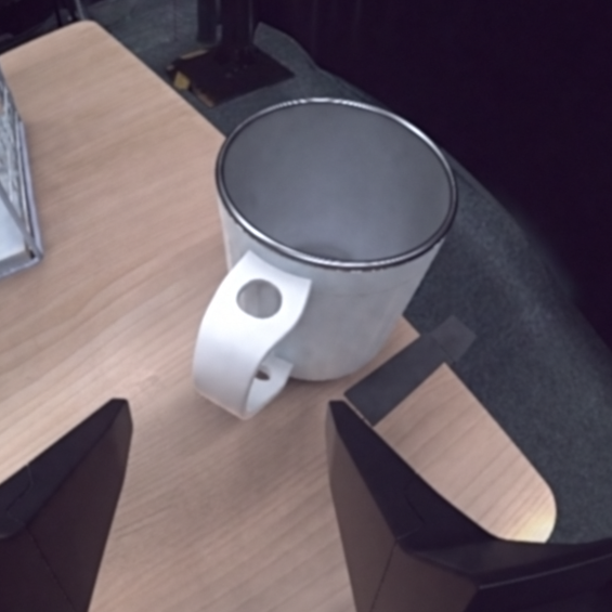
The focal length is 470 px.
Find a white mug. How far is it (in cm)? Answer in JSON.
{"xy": [361, 223], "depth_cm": 22.4}
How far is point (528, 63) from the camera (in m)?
0.74
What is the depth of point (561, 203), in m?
0.82
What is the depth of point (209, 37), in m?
1.58
